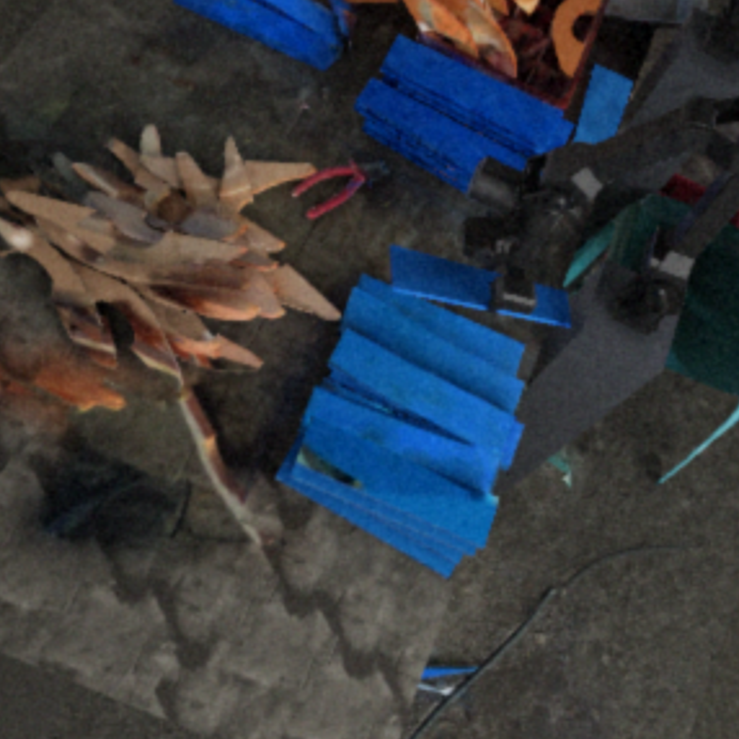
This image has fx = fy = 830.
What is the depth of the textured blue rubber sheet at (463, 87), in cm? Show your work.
True span ≈ 28.6 cm
Endpoints: (390, 51), (552, 132)
Span in the image = √((552 - 390)² + (132 - 51)²) = 181 px
Depth = focal length · true span / span in the image = 830 · 28.6 / 181 = 131.1 cm
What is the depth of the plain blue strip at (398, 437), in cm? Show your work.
True span ≈ 29.1 cm
Endpoints: (307, 407), (498, 471)
Span in the image = √((498 - 307)² + (471 - 407)²) = 201 px
Depth = focal length · true span / span in the image = 830 · 29.1 / 201 = 120.2 cm
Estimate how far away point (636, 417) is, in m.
2.14
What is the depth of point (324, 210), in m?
1.33
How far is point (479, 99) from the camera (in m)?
1.32
